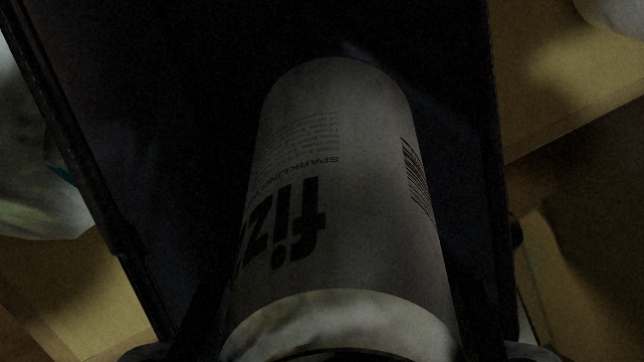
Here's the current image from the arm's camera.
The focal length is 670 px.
Between the surface at 291,209 and the drink can at 320,338, the one closer to the camera is the drink can at 320,338.
Between the surface at 418,282 and the surface at 499,308, the one closer to the camera is the surface at 418,282.
Between the surface at 177,68 and the surface at 488,358, the one closer to the camera is the surface at 488,358.
Between the surface at 160,21 and the surface at 400,173, the one closer to the camera is the surface at 400,173.
The drink can at 320,338 lies at a distance from the surface at 400,173 of about sixty-nine millimetres.
